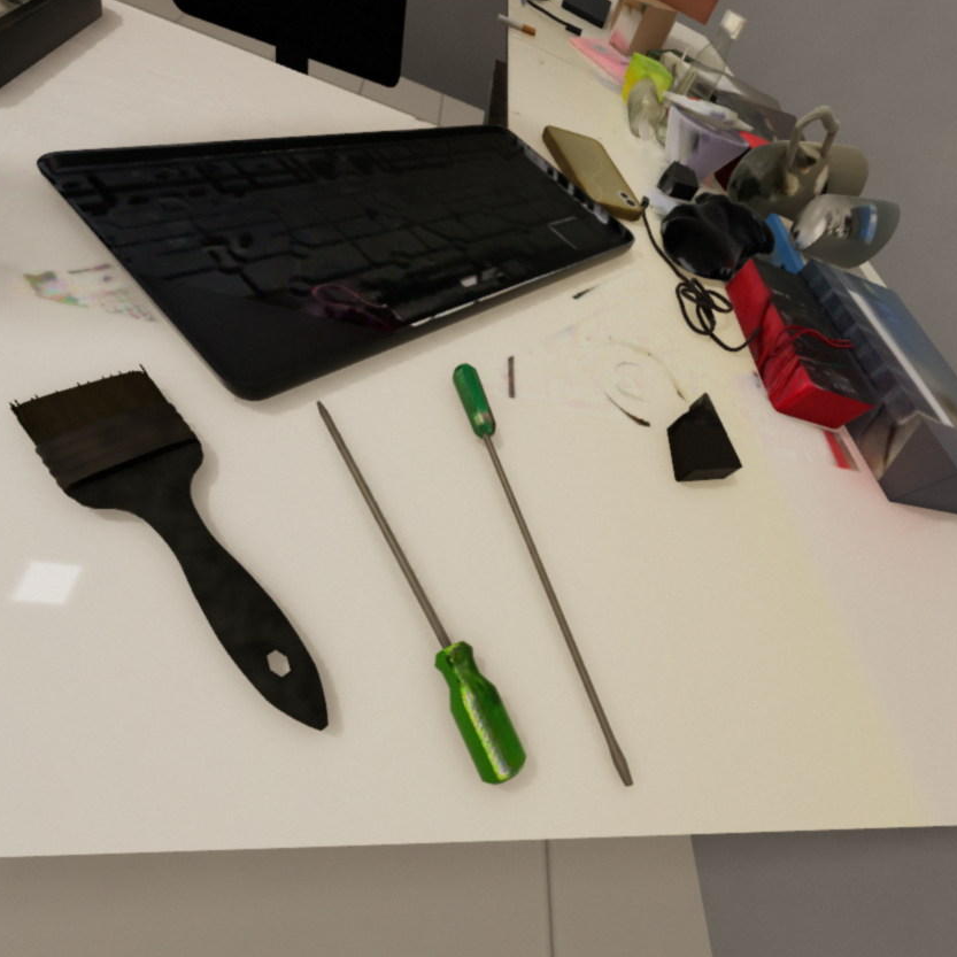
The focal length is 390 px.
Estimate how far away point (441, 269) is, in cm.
28.7
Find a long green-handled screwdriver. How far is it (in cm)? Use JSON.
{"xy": [475, 408], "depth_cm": 23.1}
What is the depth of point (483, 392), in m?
0.237
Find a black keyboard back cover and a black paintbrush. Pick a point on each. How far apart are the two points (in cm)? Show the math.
Black keyboard back cover: at (339, 218), depth ≈ 27.9 cm
Black paintbrush: at (121, 440), depth ≈ 16.6 cm
Offset in the image plane ≈ 19.5 cm
Depth offset = 27.9 − 16.6 = 11.3 cm
Total distance = √(offset in the image plane² + depth offset²) = √(19.5² + 11.3²) = 22.5 cm
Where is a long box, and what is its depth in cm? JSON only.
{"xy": [908, 423], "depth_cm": 32.5}
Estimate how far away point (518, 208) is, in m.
0.357
